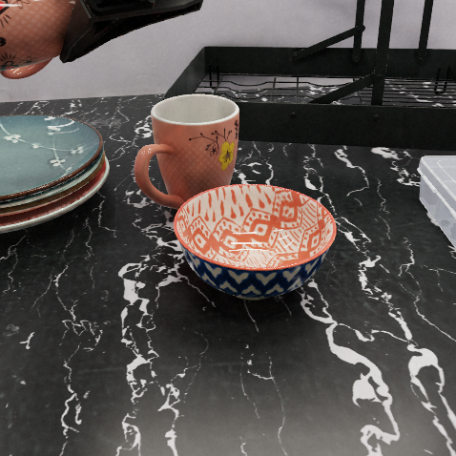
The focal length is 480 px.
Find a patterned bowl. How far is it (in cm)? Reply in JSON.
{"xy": [274, 243], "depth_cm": 39.6}
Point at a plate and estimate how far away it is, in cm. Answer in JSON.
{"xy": [49, 192], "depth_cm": 43.3}
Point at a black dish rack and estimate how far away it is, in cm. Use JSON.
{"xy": [331, 123], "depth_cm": 54.6}
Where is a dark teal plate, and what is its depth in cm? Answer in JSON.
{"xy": [38, 148], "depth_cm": 54.5}
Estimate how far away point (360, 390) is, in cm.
28.8
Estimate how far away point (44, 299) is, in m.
0.374
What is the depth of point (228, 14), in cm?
79.6
